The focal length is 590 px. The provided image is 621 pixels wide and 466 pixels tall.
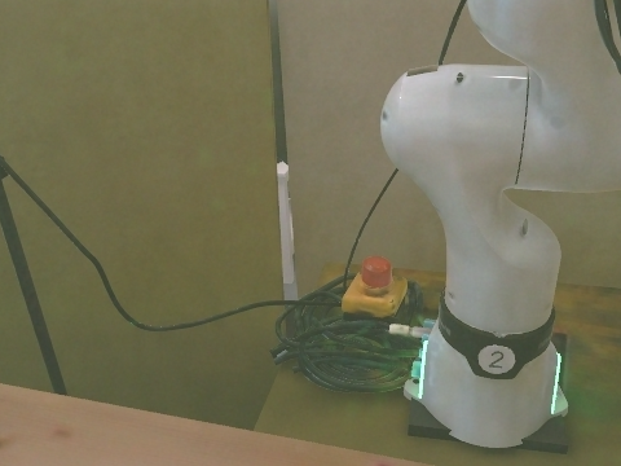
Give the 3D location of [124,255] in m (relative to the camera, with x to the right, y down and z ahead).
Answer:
(-0.327, 0.040, 1.040)

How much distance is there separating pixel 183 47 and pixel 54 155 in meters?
0.263

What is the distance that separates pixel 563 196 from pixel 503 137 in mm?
594

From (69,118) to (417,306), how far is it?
600 millimetres

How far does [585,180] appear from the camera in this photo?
0.497m

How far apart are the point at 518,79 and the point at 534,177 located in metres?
0.085

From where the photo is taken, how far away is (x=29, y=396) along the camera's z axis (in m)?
0.513

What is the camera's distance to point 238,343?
1233mm

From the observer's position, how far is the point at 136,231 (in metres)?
1.031

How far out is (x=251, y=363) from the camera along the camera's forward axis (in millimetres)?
1270

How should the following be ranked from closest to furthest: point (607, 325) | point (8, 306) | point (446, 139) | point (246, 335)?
point (446, 139)
point (607, 325)
point (8, 306)
point (246, 335)

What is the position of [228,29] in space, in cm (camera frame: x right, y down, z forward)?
(-13.4, -33.3, 96.3)

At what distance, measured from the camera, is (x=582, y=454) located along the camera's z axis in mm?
630

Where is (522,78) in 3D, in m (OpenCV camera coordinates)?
(0.179, -0.131, 0.498)

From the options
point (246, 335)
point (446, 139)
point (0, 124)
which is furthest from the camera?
point (246, 335)

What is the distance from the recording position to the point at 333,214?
1145 mm

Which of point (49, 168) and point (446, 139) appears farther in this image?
point (49, 168)

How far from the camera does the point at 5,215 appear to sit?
0.664 metres

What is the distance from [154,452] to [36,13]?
2.187 feet

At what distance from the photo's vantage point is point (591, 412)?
680mm

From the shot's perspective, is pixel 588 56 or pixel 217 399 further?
pixel 217 399

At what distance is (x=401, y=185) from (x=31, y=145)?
2.039 feet

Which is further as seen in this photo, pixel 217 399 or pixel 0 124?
pixel 217 399
